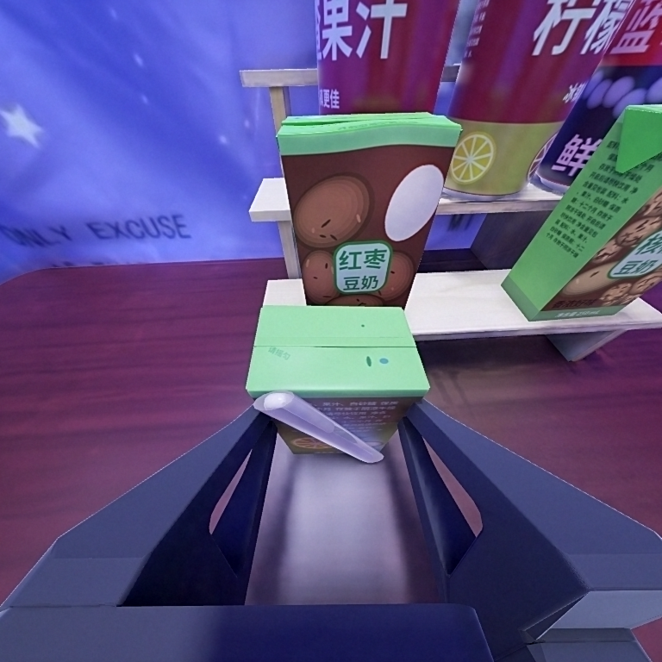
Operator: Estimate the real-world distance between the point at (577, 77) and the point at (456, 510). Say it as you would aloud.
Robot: Two hundred two millimetres.
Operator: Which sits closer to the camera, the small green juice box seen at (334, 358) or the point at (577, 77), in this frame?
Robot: The small green juice box seen at (334, 358).
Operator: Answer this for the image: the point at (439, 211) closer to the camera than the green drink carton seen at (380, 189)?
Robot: Nope.
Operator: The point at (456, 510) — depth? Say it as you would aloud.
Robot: Seventy-seven millimetres.
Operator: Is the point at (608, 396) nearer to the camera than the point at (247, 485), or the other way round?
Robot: The point at (247, 485).
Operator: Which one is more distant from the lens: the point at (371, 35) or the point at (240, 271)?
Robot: The point at (240, 271).
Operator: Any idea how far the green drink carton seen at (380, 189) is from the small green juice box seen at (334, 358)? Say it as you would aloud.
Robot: Seventy millimetres.
